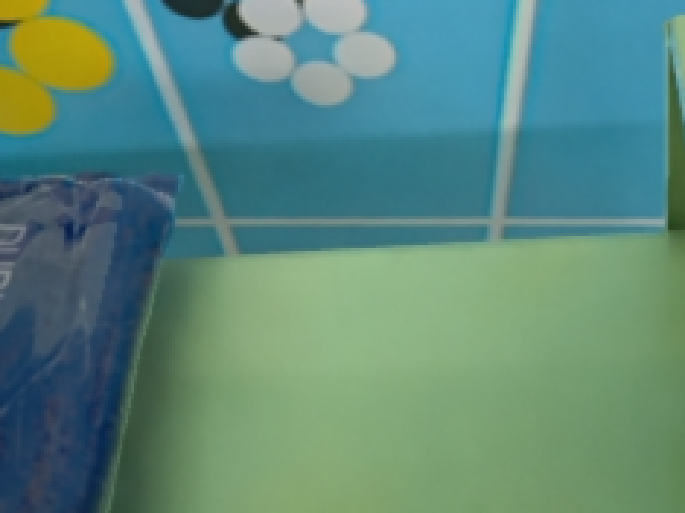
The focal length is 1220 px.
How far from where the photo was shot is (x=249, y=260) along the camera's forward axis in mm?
324

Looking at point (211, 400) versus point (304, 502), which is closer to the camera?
point (304, 502)

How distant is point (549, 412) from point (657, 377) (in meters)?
0.027

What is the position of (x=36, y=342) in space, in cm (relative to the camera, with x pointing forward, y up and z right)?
(27.4, -1.8, -6.4)

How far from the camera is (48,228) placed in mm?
294

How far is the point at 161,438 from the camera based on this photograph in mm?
295

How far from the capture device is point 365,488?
0.276 metres

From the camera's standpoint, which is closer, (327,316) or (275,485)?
(275,485)

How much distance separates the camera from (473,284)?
0.305m

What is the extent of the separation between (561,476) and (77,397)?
4.11 inches

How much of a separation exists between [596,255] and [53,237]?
0.130 m

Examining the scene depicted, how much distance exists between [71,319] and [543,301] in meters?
0.109

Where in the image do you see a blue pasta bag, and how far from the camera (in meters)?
[24,377], 0.269 meters

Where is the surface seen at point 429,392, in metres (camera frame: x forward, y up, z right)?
(0.289, -0.032, 0.021)

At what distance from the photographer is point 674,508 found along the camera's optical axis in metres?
0.258

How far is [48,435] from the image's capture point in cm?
26.0

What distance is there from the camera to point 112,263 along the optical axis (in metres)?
0.287
